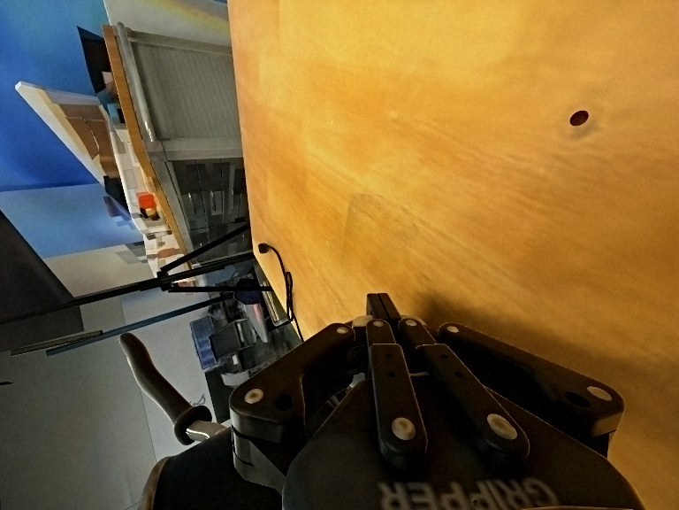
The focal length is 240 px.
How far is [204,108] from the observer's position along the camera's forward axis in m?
0.891

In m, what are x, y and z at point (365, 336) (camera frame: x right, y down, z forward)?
(0.012, 0.039, 0.116)

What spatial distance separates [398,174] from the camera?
0.576ft

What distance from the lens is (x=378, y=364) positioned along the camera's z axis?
83 millimetres

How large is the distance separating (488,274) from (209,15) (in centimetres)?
136.5

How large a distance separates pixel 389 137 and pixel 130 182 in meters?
1.309

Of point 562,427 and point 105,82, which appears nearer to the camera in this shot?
point 562,427

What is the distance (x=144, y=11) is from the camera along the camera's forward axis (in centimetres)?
86.3

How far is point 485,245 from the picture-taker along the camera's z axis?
0.135 m

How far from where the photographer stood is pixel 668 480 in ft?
0.319

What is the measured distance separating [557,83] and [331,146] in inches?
6.89

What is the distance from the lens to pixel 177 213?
1128mm

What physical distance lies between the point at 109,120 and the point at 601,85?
162.1 cm

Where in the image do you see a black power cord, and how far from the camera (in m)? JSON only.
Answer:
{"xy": [264, 250], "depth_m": 0.515}

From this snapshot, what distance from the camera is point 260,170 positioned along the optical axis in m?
0.448

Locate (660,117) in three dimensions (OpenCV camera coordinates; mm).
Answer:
(104, -44, 78)

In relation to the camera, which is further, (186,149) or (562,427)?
(186,149)

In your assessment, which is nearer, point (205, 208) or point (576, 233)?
point (576, 233)
